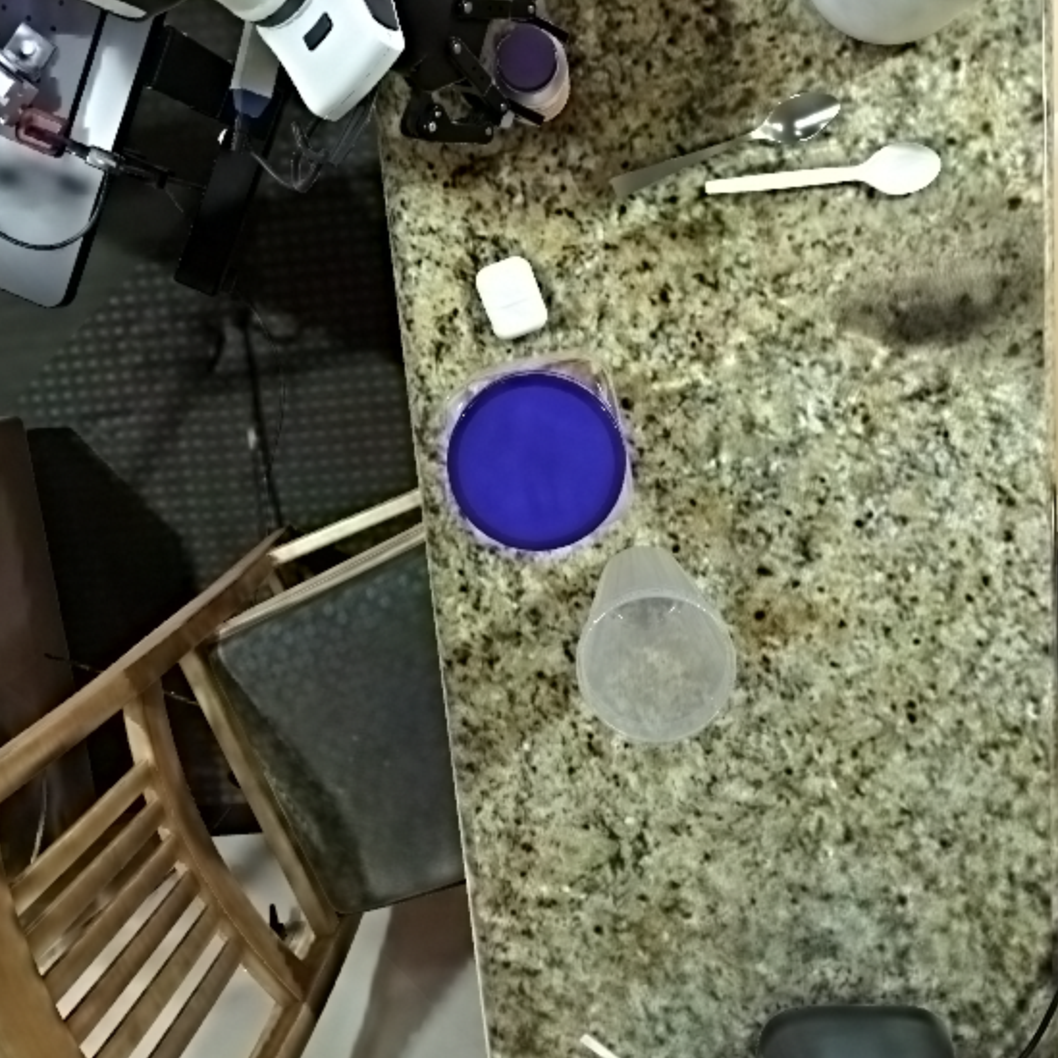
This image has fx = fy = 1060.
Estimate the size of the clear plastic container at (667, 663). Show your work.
Actual size ≈ 10.0 cm
Opposite edges: (585, 623), (735, 675)
Apparent size = sqrt((735 - 585)^2 + (675 - 623)^2) = 159 px
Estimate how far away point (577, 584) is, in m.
0.86
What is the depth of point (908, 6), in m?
0.67
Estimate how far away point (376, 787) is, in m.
1.25
